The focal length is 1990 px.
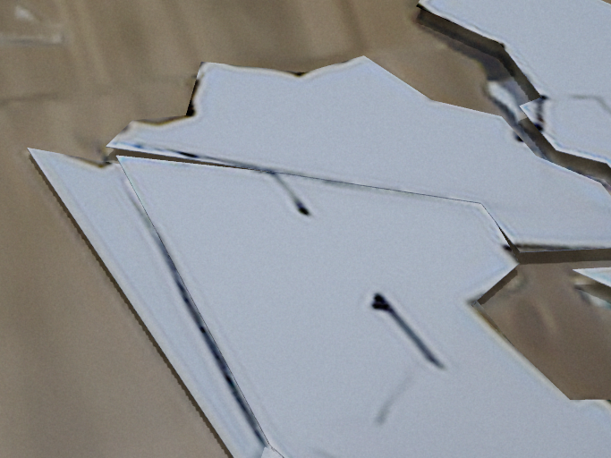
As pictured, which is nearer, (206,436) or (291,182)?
(206,436)

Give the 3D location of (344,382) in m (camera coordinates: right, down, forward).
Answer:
(0.008, 0.031, 0.401)

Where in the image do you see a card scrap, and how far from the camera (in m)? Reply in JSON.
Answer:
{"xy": [277, 275], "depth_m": 0.420}

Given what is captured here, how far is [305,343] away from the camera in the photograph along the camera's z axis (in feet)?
1.337

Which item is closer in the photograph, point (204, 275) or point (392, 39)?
point (204, 275)

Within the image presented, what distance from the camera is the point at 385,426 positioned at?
394mm

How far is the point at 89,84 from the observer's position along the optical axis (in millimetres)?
460

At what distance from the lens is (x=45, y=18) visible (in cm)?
47.6

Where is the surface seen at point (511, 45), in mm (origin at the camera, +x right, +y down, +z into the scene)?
(50, -44, 480)

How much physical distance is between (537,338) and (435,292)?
2.3 centimetres

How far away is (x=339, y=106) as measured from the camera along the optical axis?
0.459 m

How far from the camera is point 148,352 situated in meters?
0.405

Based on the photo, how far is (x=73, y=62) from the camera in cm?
46.5

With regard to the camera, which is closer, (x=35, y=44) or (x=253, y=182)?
(x=253, y=182)

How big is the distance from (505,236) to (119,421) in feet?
0.329

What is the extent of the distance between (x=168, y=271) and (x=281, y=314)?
0.086 ft

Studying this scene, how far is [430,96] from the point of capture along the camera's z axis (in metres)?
0.469

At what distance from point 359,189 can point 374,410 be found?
0.207ft
